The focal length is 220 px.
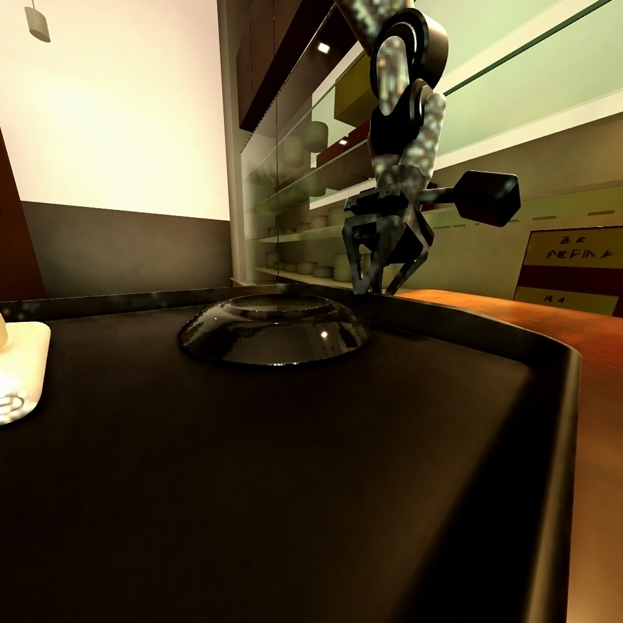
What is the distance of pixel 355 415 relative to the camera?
8.6 centimetres

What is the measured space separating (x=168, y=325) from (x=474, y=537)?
0.209 m

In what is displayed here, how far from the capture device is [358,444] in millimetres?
73

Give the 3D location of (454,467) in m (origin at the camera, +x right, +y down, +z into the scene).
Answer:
(0.043, 0.047, 0.066)

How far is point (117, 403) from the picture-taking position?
0.089m

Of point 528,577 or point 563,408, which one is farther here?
point 563,408

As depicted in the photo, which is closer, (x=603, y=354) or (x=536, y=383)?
(x=536, y=383)

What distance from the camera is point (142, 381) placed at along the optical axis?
0.104m

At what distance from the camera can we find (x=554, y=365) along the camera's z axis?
0.110 m

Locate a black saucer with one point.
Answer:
(306, 329)

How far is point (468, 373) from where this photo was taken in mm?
121

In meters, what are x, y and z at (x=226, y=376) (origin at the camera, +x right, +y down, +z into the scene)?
(-0.043, 0.033, 0.110)

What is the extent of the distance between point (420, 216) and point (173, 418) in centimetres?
26.7

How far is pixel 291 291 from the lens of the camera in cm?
32.8

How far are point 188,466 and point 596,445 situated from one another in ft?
0.464

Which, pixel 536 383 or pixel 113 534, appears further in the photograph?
pixel 536 383

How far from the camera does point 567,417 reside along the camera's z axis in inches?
2.53

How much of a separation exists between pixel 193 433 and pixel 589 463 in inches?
5.26
